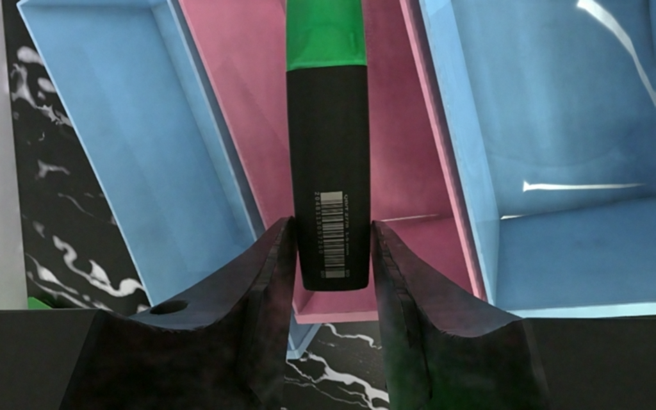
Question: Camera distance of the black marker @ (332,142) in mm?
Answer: 140 millimetres

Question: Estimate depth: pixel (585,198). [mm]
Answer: 192 millimetres

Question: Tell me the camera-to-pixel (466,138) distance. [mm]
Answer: 152 millimetres

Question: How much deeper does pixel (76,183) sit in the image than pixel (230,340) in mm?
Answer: 231 millimetres

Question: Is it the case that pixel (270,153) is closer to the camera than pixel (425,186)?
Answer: yes

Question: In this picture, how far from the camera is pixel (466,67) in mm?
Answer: 190 millimetres

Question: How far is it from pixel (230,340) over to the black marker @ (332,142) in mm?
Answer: 81 millimetres

